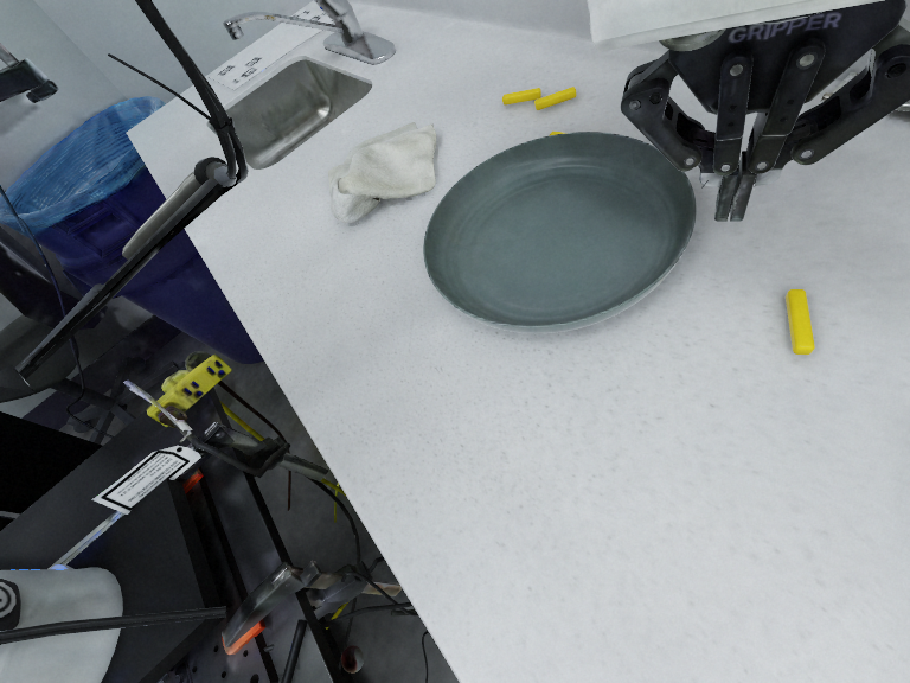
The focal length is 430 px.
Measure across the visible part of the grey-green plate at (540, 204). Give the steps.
Real span ~ 25.1 cm
Opposite edges: (429, 276), (692, 188)
Apparent span = sqrt((692 - 429)**2 + (276 - 188)**2) = 277 px
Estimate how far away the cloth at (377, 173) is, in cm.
58.5
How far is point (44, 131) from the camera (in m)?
1.39
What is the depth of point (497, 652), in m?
0.27
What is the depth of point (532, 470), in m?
0.32
